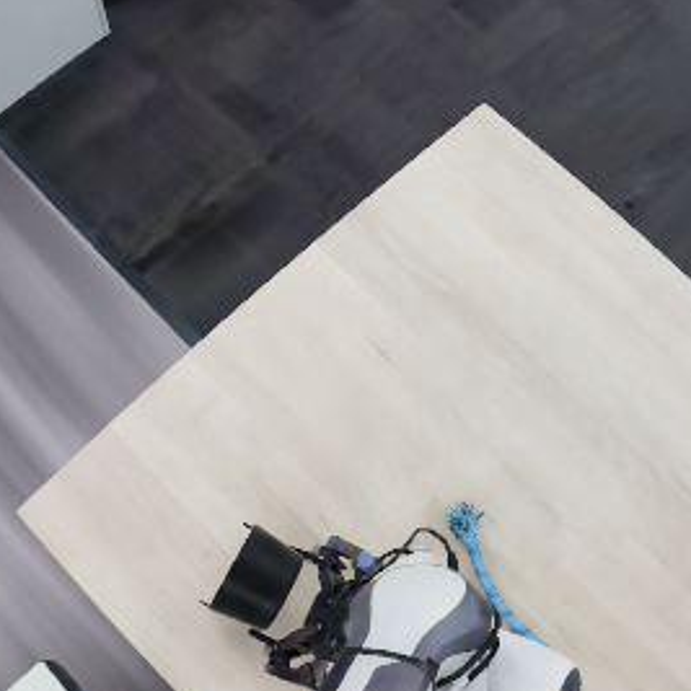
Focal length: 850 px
The camera's distance to the spot at pixel (498, 477) is greater than its distance to the black bin @ (249, 575) by 213 mm.
Between the spot at pixel (477, 645) and the spot at pixel (223, 415), the greater distance from the camera belongs to the spot at pixel (223, 415).
The segment joining the spot at pixel (94, 534) and the black bin @ (249, 575) has a length of 261 mm.
The real-world distance between the spot at pixel (159, 402) and the spot at pixel (410, 637) is approximately 548 mm.
